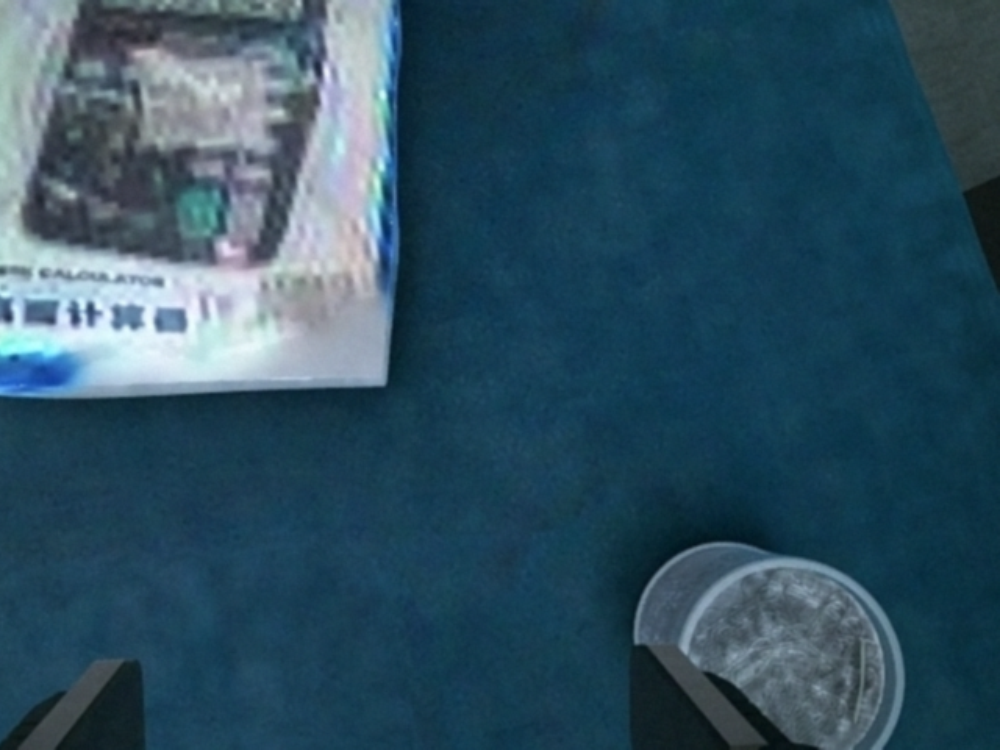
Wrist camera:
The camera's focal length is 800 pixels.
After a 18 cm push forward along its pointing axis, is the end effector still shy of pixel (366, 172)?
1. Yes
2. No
2

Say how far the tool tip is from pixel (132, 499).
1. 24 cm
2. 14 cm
2

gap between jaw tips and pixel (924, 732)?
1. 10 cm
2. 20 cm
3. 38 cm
2

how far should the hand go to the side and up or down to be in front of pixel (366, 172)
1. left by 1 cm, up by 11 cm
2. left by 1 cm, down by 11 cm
1

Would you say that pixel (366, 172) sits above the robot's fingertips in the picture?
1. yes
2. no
1

